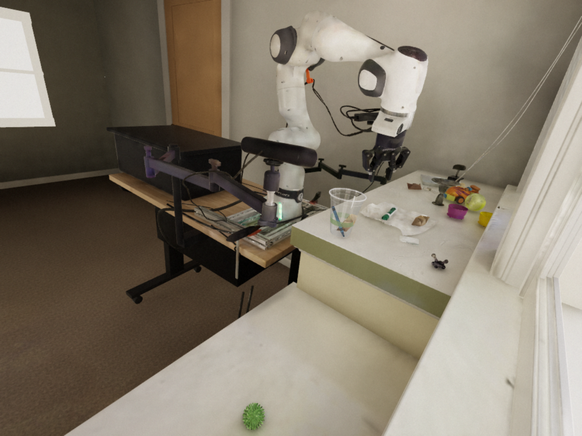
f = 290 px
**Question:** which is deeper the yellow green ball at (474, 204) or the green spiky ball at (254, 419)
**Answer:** yellow green ball

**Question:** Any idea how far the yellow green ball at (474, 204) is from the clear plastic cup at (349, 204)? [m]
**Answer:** 0.595

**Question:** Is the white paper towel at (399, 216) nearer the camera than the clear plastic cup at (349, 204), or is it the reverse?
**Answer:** clear plastic cup

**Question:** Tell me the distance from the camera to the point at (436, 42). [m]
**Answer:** 1.410

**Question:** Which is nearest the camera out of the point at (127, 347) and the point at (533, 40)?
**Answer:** point at (533, 40)

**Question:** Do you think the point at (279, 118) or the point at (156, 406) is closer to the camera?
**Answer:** point at (156, 406)

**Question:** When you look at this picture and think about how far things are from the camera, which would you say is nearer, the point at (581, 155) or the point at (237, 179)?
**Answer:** point at (581, 155)

